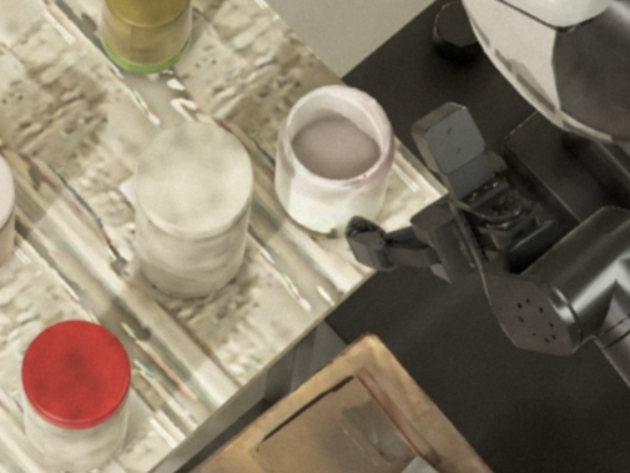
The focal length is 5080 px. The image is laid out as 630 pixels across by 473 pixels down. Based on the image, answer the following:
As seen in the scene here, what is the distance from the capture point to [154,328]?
4.62 m

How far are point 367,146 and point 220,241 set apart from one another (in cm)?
19.7

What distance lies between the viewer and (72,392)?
173.84 inches

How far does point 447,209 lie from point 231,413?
110.1 cm

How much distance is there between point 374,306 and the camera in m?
5.16

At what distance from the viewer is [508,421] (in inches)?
202.05

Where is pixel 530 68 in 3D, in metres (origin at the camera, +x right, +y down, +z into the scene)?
(0.183, -0.143, 4.328)

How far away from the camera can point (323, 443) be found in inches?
182.24

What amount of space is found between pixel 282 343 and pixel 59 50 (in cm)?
34.9

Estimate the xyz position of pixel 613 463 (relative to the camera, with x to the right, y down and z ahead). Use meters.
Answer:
(0.300, 0.229, 5.123)

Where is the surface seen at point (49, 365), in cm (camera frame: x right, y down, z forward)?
(-23.1, 11.2, 442.2)

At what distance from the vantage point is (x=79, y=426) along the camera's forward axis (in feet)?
14.48

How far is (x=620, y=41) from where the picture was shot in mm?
4156

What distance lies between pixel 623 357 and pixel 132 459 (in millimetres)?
588

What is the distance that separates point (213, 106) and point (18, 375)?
31.4 cm

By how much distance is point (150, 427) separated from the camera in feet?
15.04

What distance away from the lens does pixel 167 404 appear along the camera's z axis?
459.3 cm

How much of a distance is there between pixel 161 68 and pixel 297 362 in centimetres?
43.8
